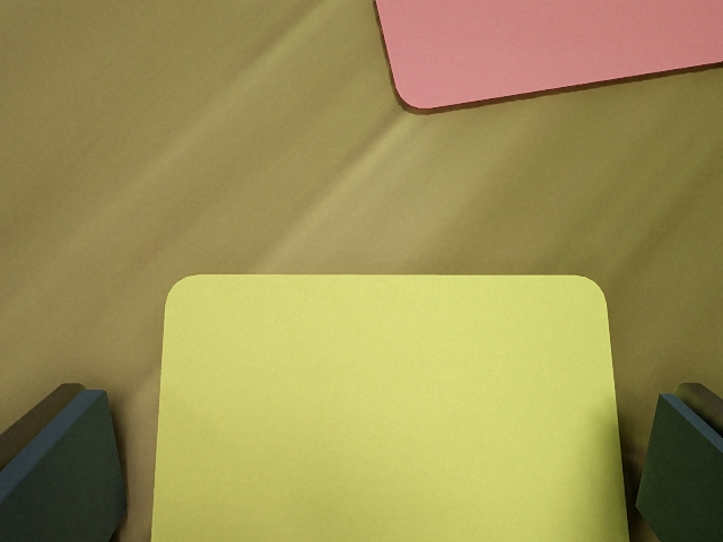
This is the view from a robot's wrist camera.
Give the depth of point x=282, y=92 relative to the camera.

It's 3.6 inches away.

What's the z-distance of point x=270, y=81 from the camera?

Maybe 3.6 inches.

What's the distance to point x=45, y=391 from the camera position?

About 3.1 inches from the camera.

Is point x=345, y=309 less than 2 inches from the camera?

No

